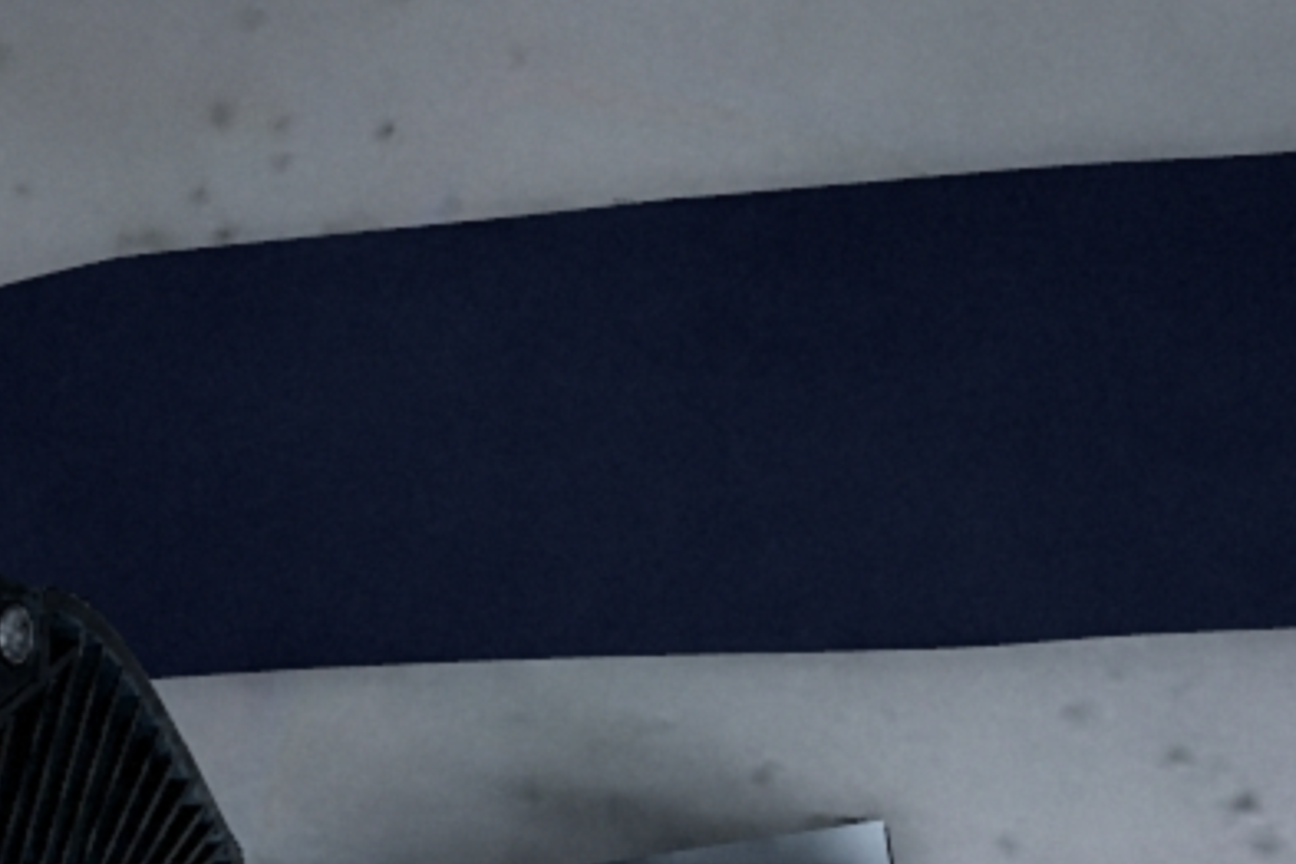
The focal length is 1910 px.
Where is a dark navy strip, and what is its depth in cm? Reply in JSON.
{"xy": [1182, 427], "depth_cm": 22.7}
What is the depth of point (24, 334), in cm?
25.0
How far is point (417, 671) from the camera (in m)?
0.237
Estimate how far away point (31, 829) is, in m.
0.150
